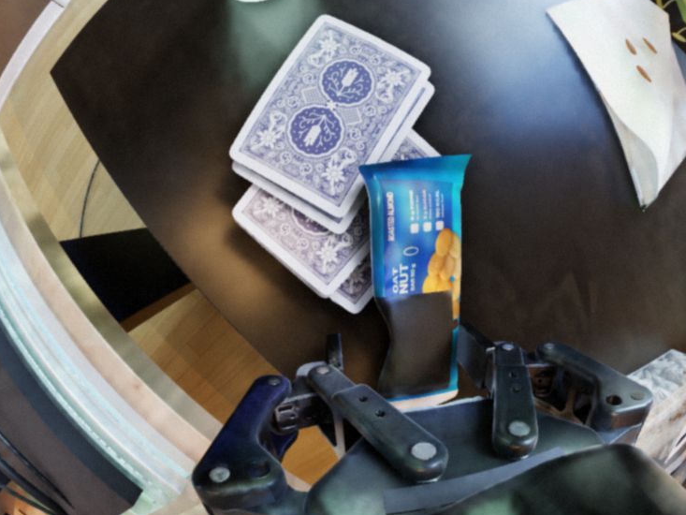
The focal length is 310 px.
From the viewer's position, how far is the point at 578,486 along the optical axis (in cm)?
2.4

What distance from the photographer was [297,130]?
0.133 metres

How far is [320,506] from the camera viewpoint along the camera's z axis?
2.09 inches

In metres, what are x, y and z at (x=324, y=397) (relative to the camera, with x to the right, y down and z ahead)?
(-0.006, 0.047, 0.097)

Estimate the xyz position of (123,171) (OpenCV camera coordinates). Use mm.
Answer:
(-130, -51, 148)

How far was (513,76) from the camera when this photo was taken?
14.2cm

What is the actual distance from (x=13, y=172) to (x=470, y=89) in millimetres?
401

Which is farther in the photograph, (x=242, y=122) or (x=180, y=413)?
(x=180, y=413)

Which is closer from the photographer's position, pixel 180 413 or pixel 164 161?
pixel 164 161

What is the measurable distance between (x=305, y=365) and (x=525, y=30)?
0.232 meters

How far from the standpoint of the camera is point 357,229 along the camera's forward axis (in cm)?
14.5

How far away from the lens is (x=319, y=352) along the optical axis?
0.166 metres

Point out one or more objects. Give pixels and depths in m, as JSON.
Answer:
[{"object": "playing cards", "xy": [288, 236], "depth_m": 0.145}, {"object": "packet", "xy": [411, 364], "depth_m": 0.153}, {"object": "playing card", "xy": [353, 120], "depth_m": 0.133}]

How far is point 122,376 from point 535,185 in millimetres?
321

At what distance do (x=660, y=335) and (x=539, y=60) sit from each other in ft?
0.855

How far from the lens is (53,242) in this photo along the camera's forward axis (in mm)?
194

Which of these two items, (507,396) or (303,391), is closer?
(507,396)

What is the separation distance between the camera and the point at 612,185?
0.501ft
